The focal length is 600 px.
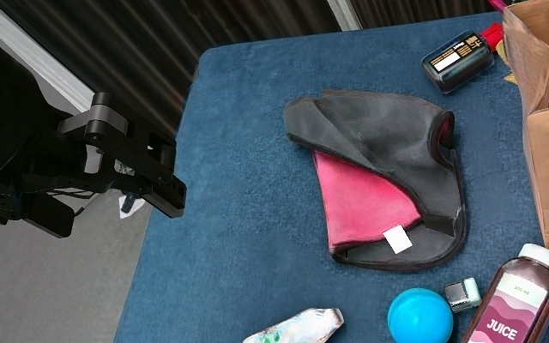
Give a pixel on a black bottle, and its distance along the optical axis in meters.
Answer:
(472, 52), 0.711 meters

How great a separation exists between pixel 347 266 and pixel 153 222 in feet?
0.986

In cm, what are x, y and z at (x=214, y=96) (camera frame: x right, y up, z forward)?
(-9.0, 11.4, 91.1)

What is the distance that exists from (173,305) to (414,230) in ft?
1.048

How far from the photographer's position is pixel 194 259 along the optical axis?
78.8 centimetres

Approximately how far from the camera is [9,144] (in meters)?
0.287

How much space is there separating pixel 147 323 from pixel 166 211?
44.8 cm

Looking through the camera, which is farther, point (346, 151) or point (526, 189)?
point (346, 151)

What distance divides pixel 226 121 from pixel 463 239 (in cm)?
38.9

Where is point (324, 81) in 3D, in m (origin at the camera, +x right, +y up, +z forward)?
(0.069, 0.125, 0.833)

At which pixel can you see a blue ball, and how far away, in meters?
[405,321], 0.572 meters

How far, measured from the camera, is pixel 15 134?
287mm

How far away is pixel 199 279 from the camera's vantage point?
77.0cm

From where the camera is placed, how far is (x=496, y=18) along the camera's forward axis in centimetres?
76.0

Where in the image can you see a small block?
(460, 301)

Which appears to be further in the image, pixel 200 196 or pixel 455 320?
pixel 200 196

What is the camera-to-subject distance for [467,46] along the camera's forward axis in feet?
2.354

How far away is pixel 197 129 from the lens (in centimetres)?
89.5

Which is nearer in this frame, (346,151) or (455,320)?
(455,320)

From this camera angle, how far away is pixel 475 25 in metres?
0.768
